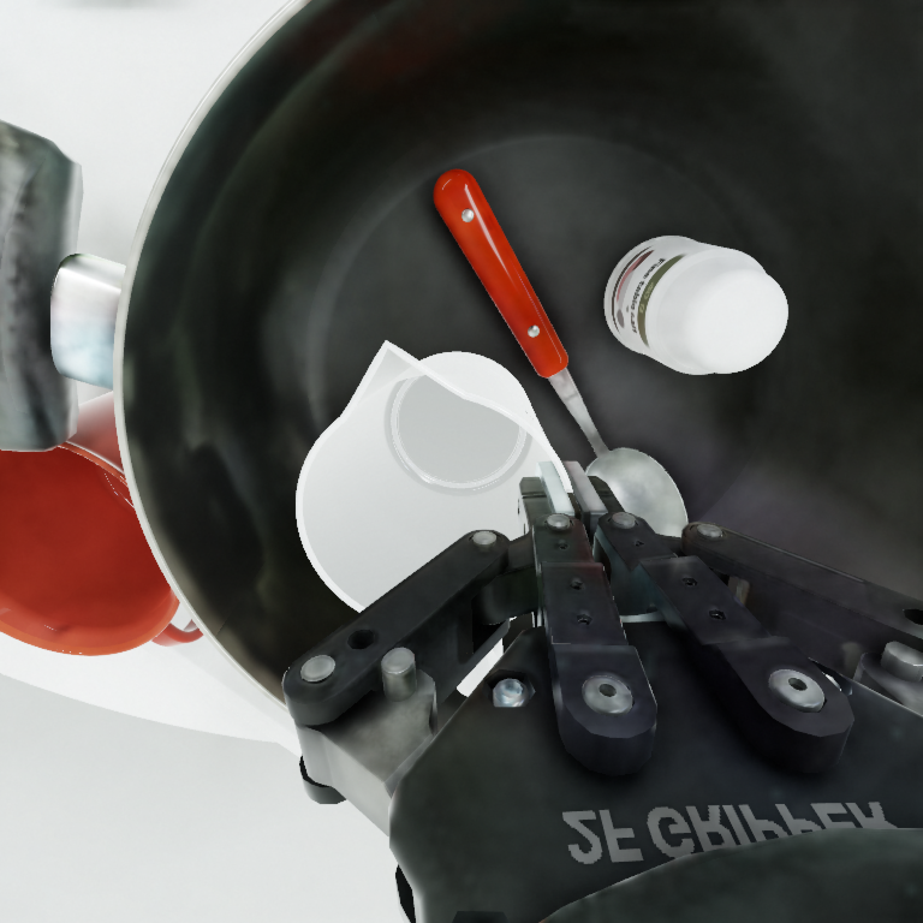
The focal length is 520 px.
From the wrist camera, does the spoon seen at (656, 488) show up left or right of the gripper? Answer in a sentence.
Answer: Pretty sure it's right.
How far forward along the gripper's pointing direction does the spoon seen at (656, 488) sit relative to the gripper's fingertips (centimetres)? A rough figure will do. Tell me briefly.
Answer: Approximately 6 centimetres.
